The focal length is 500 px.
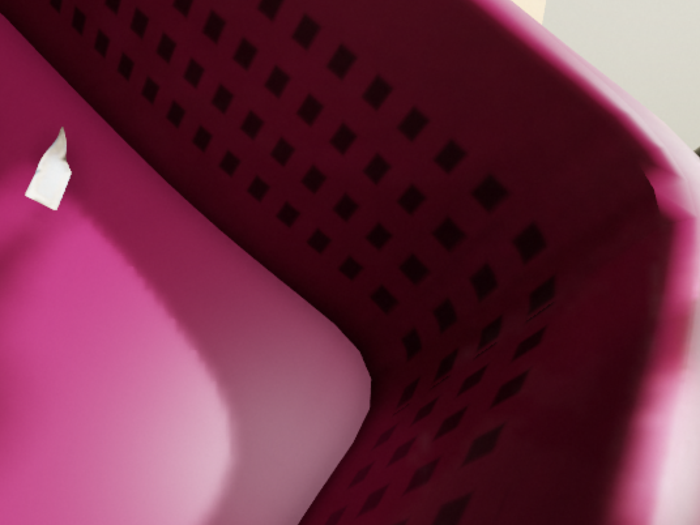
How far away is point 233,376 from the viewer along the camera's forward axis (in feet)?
0.454

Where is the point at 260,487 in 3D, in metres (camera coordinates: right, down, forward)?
(-0.025, 0.057, 0.126)

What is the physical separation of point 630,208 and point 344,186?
67mm

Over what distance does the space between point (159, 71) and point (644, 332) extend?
142mm

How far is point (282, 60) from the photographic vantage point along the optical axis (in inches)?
5.35

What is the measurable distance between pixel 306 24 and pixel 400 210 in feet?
0.182

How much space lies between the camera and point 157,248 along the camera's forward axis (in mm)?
148

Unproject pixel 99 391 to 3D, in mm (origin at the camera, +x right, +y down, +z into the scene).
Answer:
(-64, 32, 115)

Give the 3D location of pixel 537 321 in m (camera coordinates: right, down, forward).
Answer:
(0.034, 0.012, 0.110)

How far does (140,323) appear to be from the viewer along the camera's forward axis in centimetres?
13.1

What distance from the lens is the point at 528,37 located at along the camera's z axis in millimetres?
116

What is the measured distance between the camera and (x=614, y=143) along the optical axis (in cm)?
11.1

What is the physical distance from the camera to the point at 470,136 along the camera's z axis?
0.415 ft

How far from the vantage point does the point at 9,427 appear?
0.325ft

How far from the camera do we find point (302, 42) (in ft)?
0.434
